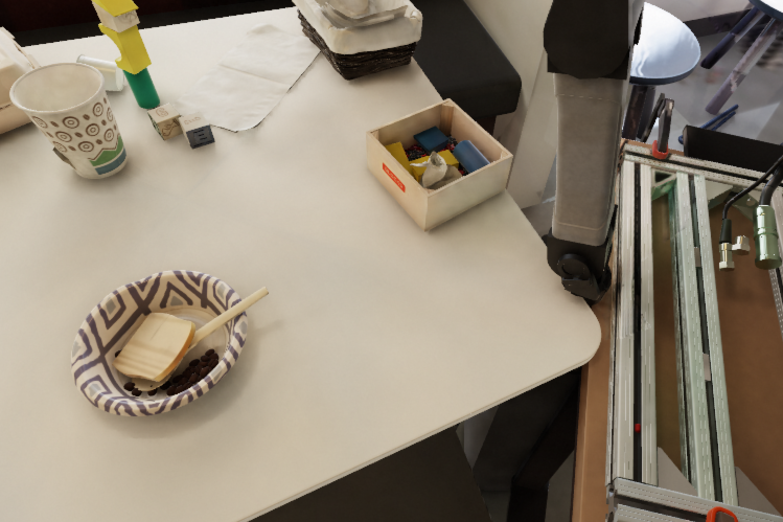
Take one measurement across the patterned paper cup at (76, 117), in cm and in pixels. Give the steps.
Actual span ~ 8.3 cm
Opposite edges: (50, 142), (105, 91)
Span in pixels = sqrt((105 - 50)**2 + (142 - 91)**2) = 75 px
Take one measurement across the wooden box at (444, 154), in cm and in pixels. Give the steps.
Actual span ~ 15.0 cm
Opposite edges: (384, 188), (487, 132)
Span in pixels = sqrt((487 - 384)**2 + (188 - 132)**2) = 117 px
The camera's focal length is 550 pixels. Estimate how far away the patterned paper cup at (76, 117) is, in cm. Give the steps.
Depth = focal length * actual span / span in pixels = 550 * 8.3 / 75 = 60.9 cm
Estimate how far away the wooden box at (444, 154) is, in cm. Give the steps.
Depth = focal length * actual span / span in pixels = 550 * 15.0 / 117 = 70.5 cm
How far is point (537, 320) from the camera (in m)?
0.611
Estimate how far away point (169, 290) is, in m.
0.560
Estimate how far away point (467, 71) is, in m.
1.312
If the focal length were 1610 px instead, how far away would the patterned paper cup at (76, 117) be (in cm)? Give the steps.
Depth = focal length * actual span / span in pixels = 1610 * 8.3 / 75 = 178.2 cm
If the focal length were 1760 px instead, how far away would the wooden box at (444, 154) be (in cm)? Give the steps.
Depth = focal length * actual span / span in pixels = 1760 * 15.0 / 117 = 225.6 cm
